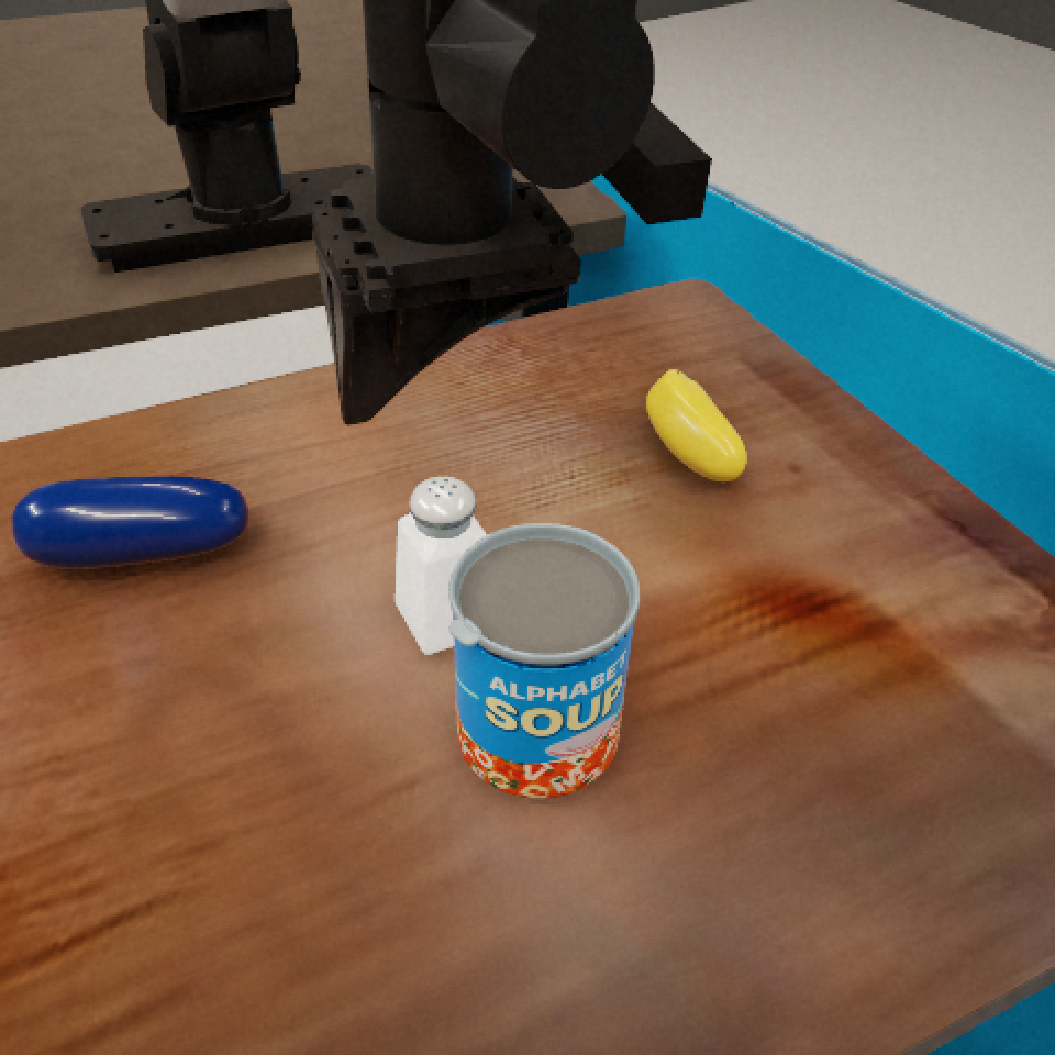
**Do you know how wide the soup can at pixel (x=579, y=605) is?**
6.7 cm

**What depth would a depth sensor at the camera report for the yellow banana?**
53.4 cm

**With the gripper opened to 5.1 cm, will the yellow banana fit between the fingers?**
yes

